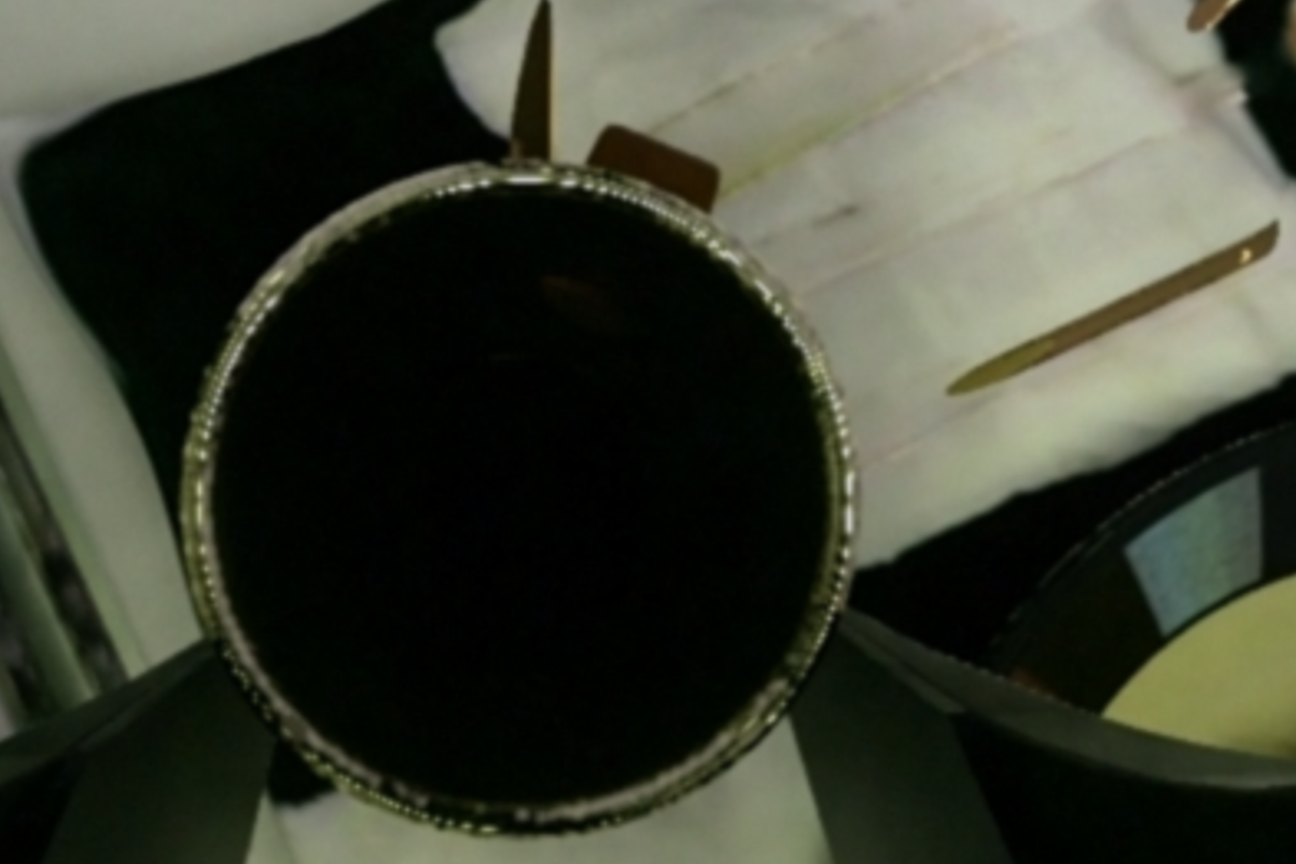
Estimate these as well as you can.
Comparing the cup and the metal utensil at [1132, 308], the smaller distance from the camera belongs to the cup.
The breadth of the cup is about 0.08 metres.
